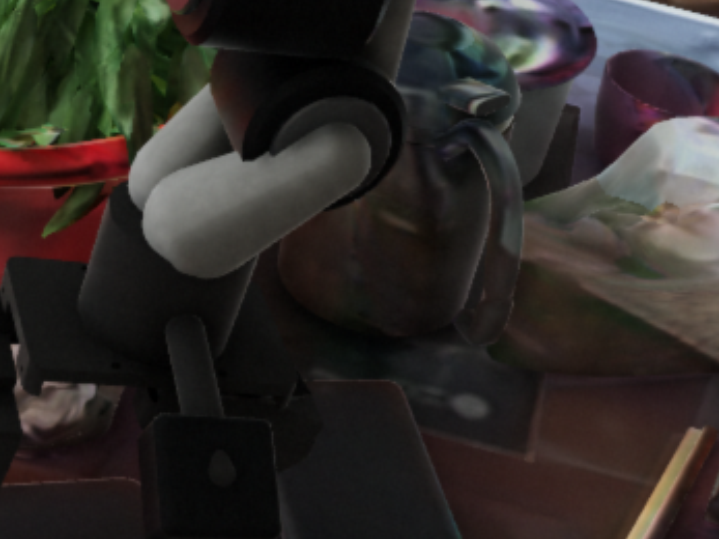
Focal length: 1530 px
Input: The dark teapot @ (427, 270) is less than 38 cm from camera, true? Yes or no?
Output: no
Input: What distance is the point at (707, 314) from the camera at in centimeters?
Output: roughly 81.2 cm
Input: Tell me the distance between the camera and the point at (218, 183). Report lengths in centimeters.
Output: roughly 50.8 cm
